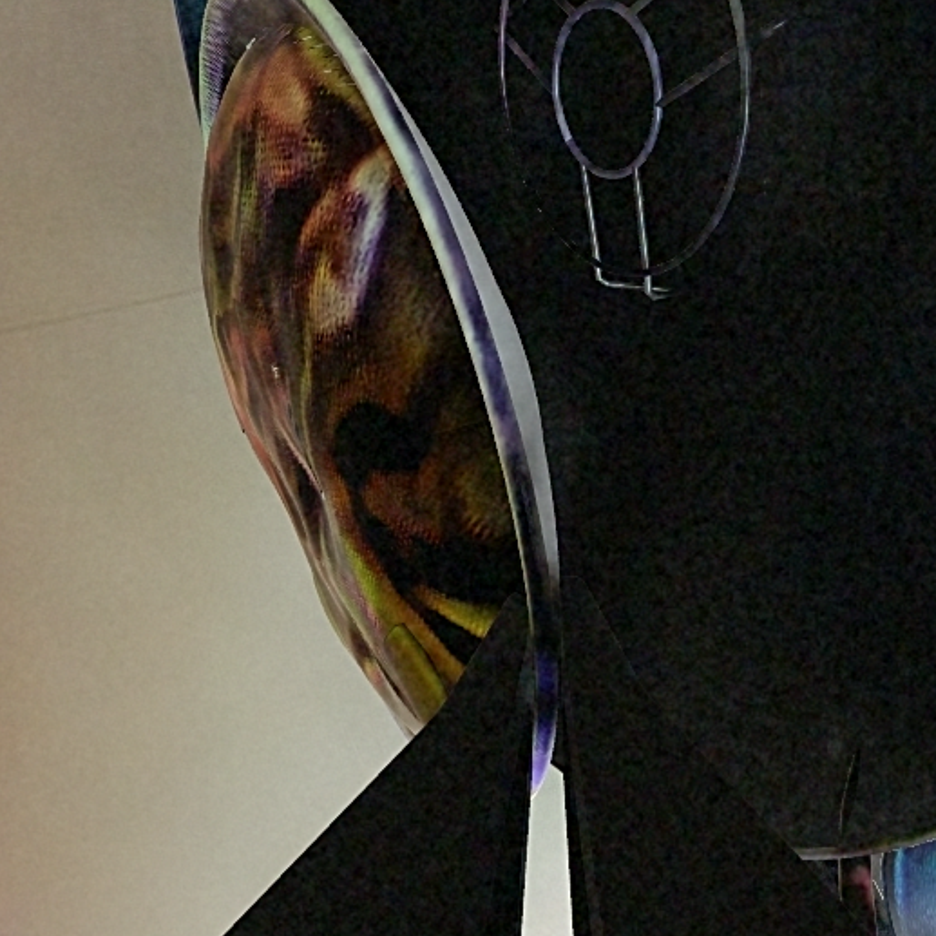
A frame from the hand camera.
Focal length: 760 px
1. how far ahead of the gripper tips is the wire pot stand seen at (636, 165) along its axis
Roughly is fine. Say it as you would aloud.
nineteen centimetres
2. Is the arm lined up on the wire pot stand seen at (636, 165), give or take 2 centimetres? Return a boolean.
false
